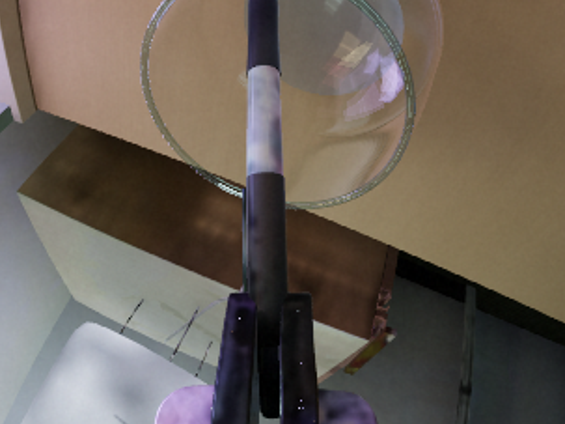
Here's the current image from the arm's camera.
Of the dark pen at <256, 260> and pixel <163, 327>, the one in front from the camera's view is the dark pen at <256, 260>.
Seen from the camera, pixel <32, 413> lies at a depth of 36 cm.
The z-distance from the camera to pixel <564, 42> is 13 cm.
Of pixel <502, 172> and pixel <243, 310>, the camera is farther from pixel <502, 172>.
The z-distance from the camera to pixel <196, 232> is 50 cm.
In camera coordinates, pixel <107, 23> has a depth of 19 cm.
